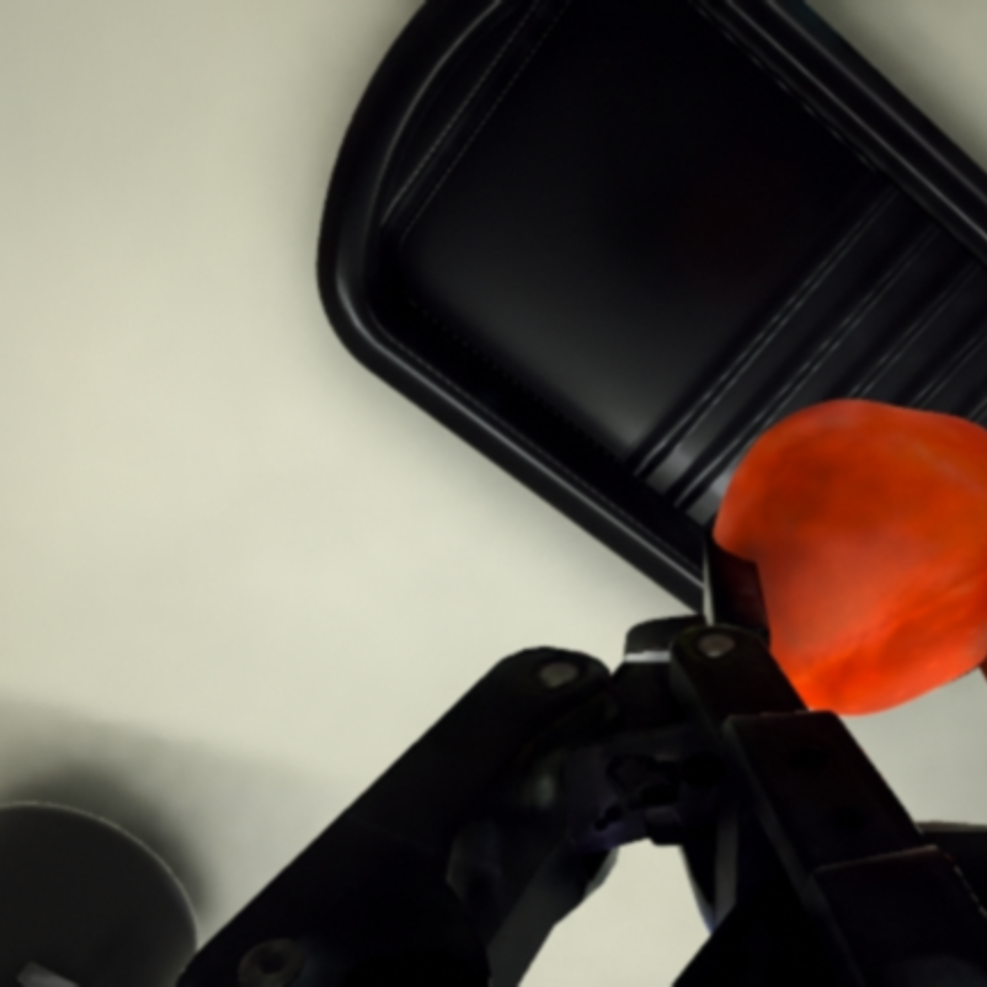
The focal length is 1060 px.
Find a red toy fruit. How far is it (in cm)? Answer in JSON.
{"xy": [883, 595], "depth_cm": 14.5}
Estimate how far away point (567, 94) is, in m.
0.31
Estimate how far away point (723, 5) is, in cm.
27.0
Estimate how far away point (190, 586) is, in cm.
37.3
